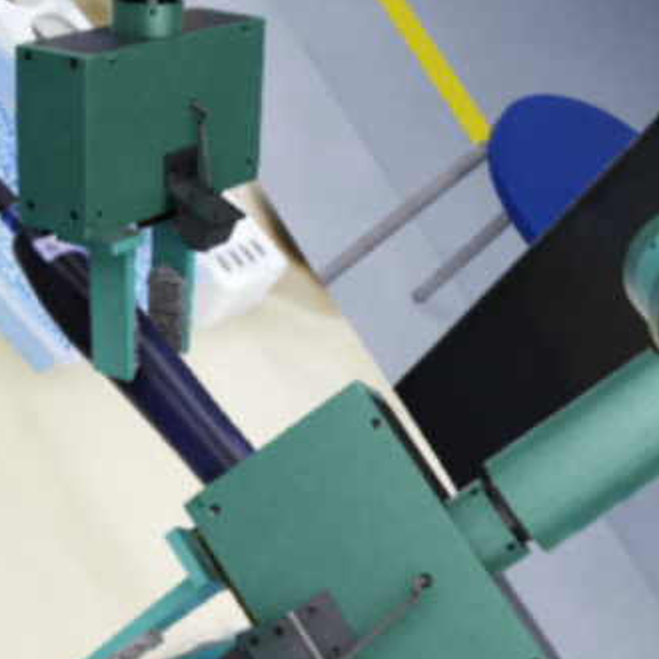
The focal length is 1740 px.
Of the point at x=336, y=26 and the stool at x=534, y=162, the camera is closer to the stool at x=534, y=162.
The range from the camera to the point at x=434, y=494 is 26.4 inches.
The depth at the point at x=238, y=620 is 40.2 inches.
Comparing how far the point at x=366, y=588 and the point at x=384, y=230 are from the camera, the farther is the point at x=384, y=230.
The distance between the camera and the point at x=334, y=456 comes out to 26.9 inches.
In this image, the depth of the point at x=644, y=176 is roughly 46.4 inches.
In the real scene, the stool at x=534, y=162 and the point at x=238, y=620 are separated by 43.3 inches, point to point.
